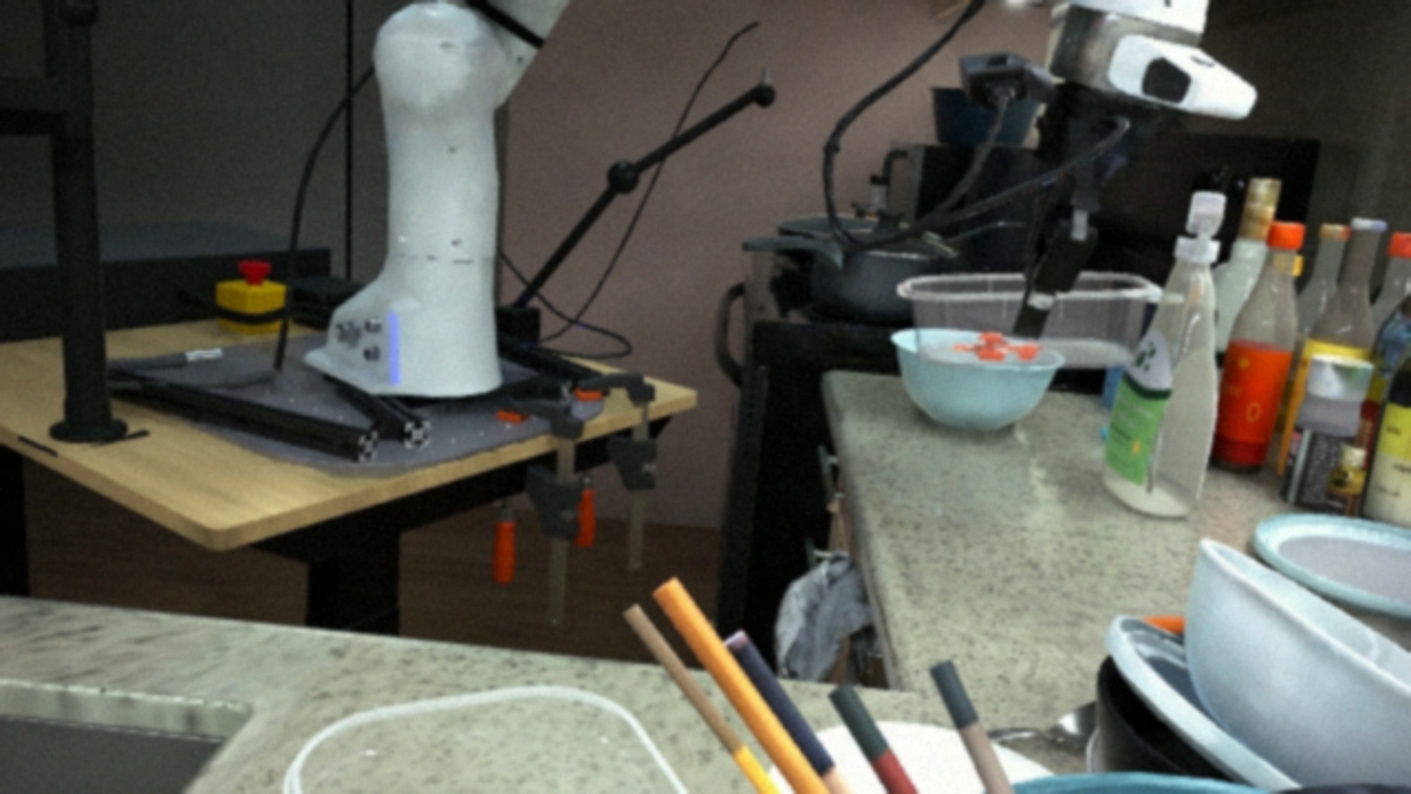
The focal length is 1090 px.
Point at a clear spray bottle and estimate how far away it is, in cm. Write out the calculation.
Location: (1180, 400)
Edge pixels: (1121, 377), (1216, 396)
Size in the image = sqrt((1216 - 1121)^2 + (396 - 377)^2) = 97 px
Real size ≈ 8.6 cm
Distance = focal length * real size / size in the image = 1090 * 8.6 / 97 = 96.6 cm
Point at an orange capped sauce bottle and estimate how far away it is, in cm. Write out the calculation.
Location: (1257, 360)
Edge pixels: (1231, 474), (1282, 249)
Size in the image = sqrt((1282 - 1231)^2 + (474 - 249)^2) = 231 px
Real size ≈ 22.4 cm
Distance = focal length * real size / size in the image = 1090 * 22.4 / 231 = 105.7 cm
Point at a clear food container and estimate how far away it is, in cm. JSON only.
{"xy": [957, 323], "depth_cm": 82.7}
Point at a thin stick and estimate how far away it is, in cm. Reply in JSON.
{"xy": [865, 737], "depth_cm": 30.9}
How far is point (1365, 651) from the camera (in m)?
0.511
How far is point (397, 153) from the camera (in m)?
1.081
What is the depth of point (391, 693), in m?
0.565
